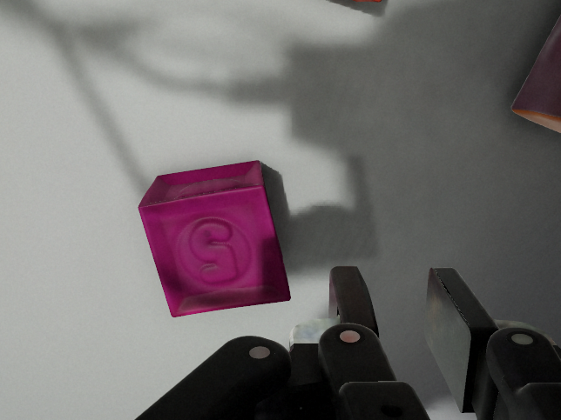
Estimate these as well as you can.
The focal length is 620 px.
Straight-line distance, pixel [139, 22] to the magenta block located at [206, 262]: 0.114 m.
The distance from the camera to the magenta block located at [206, 262] is 0.271 m.
The distance from the camera to pixel [81, 141] minus the distance to pixel [545, 338] comes out to 0.176 m.
